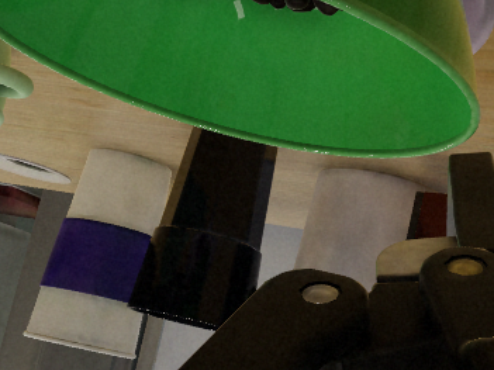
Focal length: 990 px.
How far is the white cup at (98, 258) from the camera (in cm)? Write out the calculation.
True span ~ 16.0 cm
Edges: (79, 348), (122, 150)
Span in pixels = sqrt((122 - 79)**2 + (348 - 150)**2) = 203 px
Depth = focal length * true span / span in pixels = 990 * 16.0 / 203 = 78.0 cm
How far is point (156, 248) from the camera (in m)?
0.60
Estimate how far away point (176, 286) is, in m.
0.59
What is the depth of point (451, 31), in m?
0.26
